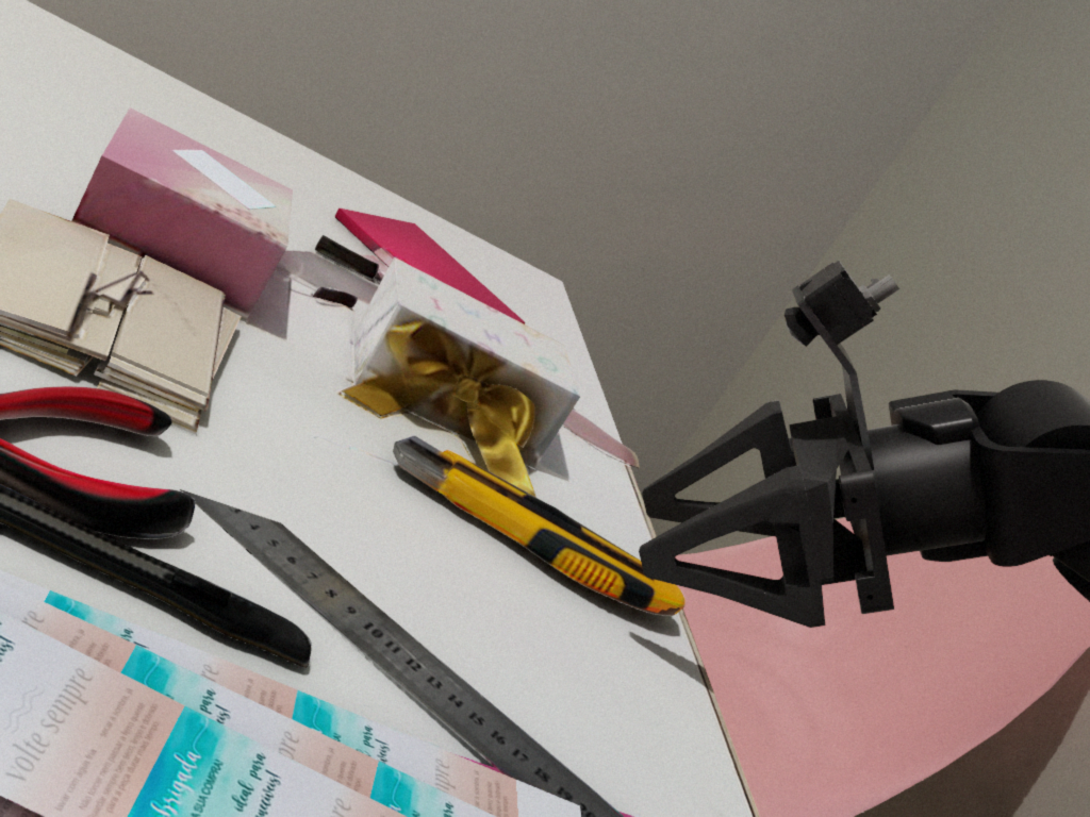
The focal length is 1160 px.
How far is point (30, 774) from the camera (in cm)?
27.8
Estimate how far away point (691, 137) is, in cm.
190.6
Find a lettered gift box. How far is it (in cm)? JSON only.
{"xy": [456, 372], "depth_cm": 58.4}
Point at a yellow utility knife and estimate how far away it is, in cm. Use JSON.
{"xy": [620, 580], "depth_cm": 52.7}
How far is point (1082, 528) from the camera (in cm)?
47.4
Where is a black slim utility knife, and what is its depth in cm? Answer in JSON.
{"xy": [106, 552], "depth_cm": 37.0}
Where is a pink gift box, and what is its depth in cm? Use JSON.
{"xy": [137, 174], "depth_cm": 52.6}
